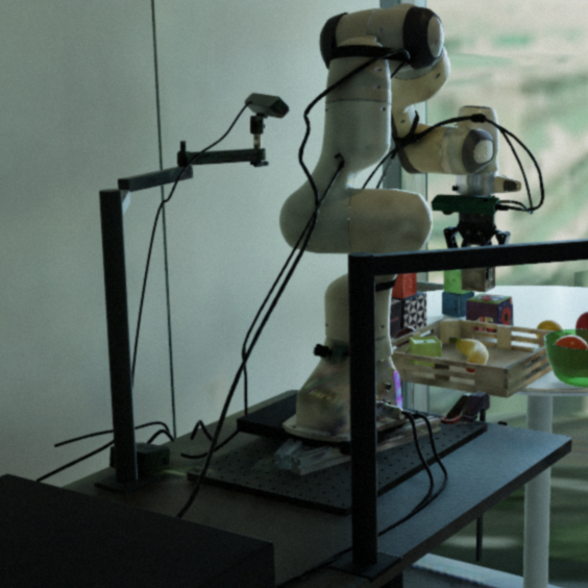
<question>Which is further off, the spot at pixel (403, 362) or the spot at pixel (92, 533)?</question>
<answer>The spot at pixel (403, 362) is the more distant one.</answer>
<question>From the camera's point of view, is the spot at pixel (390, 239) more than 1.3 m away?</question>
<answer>Yes.</answer>
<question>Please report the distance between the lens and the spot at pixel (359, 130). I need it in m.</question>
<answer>Approximately 1.99 m.</answer>
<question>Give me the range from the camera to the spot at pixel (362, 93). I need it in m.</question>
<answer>1.99 m.</answer>
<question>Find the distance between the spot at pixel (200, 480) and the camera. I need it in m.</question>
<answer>Estimated at 1.76 m.</answer>
